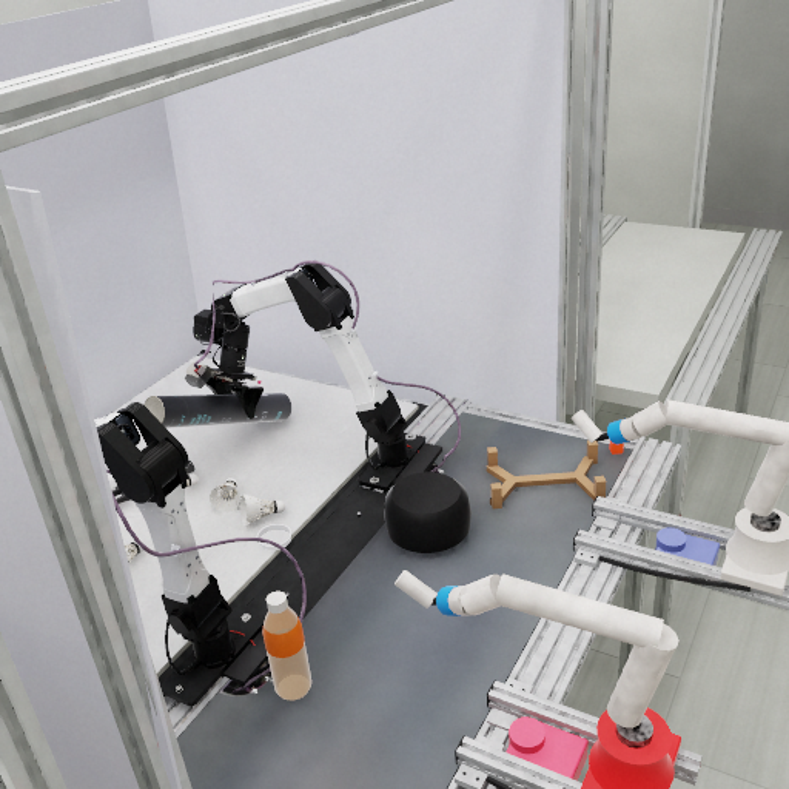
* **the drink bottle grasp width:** 0.06 m
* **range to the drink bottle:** 1.32 m
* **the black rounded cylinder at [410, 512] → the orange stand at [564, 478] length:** 0.37 m
